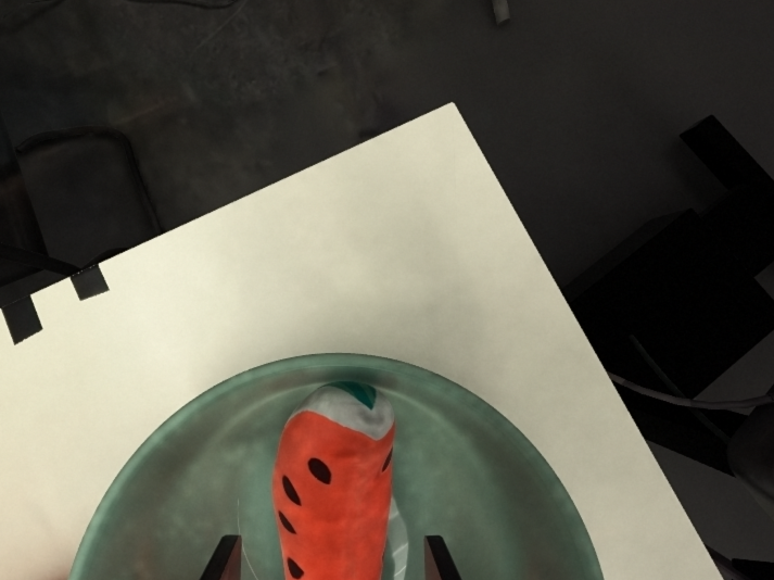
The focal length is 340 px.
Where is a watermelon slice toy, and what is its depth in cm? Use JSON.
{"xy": [324, 531], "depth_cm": 12.7}
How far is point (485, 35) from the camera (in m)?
1.082
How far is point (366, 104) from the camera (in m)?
1.047
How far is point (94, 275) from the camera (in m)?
0.202
